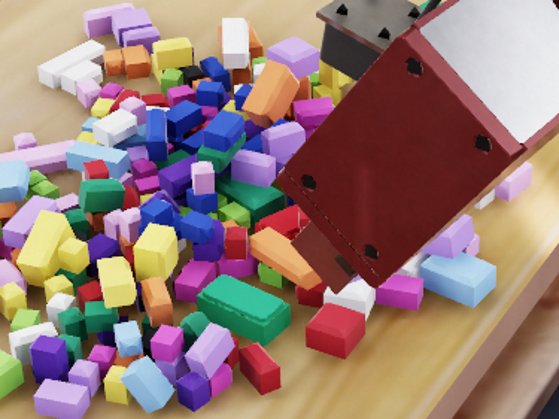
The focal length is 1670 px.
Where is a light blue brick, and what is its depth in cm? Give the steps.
Location: (464, 287)
Edges: (423, 262), (491, 289)
Size in the image = √((491 - 423)² + (289 - 262)²) = 73 px
Real size ≈ 2.8 cm
Depth = focal length × real size / size in the image = 1670 × 2.8 / 73 = 64.1 cm
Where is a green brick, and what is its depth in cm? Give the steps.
Location: (230, 293)
Edges: (202, 290), (286, 328)
Size in the image = √((286 - 202)² + (328 - 290)²) = 92 px
Real size ≈ 3.4 cm
Depth = focal length × real size / size in the image = 1670 × 3.4 / 92 = 61.7 cm
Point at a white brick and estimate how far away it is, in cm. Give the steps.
Location: (66, 61)
Edges: (40, 80), (104, 47)
Size in the image = √((104 - 40)² + (80 - 47)²) = 72 px
Real size ≈ 3.4 cm
Depth = focal length × real size / size in the image = 1670 × 3.4 / 72 = 78.9 cm
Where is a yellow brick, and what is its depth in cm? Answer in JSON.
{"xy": [40, 246], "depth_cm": 63.3}
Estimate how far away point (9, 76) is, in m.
0.77
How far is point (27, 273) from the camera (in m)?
0.64
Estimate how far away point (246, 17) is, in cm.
81.6
